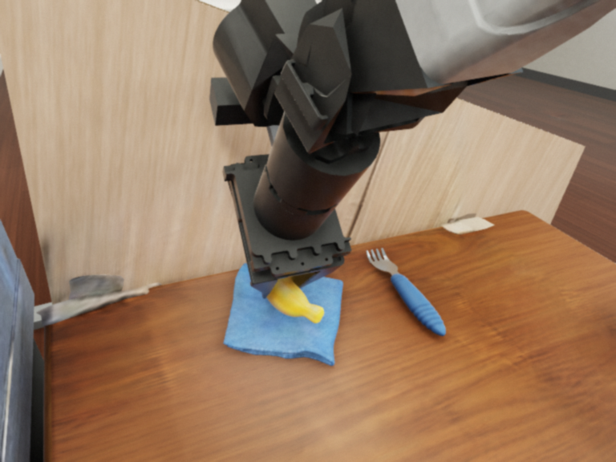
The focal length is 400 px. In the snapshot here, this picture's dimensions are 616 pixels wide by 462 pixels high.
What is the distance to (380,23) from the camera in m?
0.144

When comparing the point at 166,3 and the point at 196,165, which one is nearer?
the point at 166,3

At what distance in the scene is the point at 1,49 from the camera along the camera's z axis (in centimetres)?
28.2

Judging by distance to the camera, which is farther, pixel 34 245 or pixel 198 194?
pixel 34 245

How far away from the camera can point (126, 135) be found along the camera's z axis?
1.129 feet

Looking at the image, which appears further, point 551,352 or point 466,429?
point 551,352

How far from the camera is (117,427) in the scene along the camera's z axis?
0.974ft

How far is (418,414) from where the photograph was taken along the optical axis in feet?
1.050

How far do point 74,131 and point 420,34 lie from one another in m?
0.297

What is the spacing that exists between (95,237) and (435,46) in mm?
353

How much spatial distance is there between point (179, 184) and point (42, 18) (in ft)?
0.521

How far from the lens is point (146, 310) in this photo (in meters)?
0.397

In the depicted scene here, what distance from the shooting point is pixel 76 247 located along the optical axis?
14.87 inches

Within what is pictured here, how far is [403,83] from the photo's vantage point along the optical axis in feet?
0.473

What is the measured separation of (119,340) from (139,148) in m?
0.172

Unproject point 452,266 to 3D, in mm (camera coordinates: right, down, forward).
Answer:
(174, 43, 487)

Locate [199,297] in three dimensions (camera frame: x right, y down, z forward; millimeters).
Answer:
(-112, 68, 418)
